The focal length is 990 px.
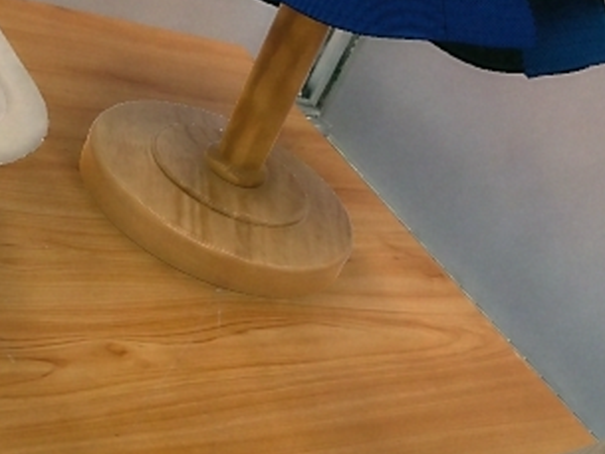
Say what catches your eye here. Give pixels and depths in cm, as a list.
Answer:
- wooden hat stand [193, 199]: 50.9 cm

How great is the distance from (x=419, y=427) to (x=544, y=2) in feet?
0.680

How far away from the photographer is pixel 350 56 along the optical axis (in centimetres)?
82.4

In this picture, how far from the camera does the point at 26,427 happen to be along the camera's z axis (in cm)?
36.5

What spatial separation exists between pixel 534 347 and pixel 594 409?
6.1 centimetres

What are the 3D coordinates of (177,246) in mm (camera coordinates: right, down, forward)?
(-60, 10, 485)

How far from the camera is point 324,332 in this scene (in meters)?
0.506

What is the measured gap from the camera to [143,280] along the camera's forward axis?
473 millimetres

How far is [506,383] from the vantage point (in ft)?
1.794

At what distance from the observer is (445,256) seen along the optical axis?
0.744 meters

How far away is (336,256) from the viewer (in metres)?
0.532

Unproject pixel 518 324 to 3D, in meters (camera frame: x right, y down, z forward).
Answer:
(0.154, 0.069, 0.691)

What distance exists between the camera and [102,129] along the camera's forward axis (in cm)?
53.0
